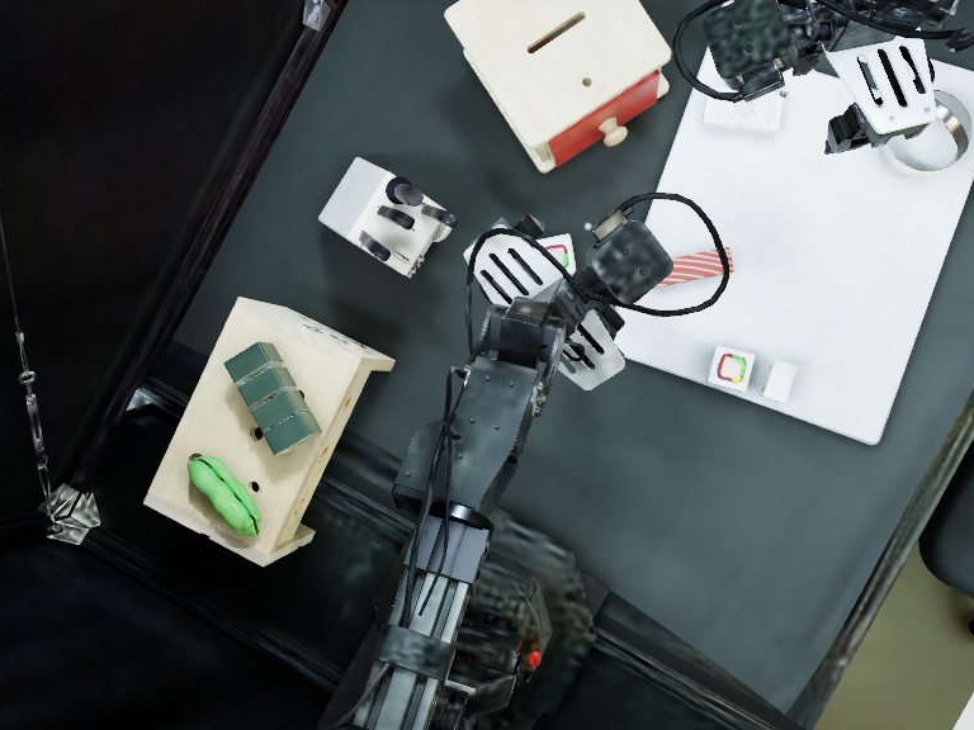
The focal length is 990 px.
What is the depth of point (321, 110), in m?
1.008
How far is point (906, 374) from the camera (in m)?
0.929
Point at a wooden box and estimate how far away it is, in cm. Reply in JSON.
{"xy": [545, 62], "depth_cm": 86.9}
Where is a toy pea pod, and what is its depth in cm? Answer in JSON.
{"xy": [236, 516], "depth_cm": 84.6}
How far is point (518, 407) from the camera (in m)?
0.641
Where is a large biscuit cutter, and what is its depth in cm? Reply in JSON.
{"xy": [959, 124], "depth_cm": 84.6}
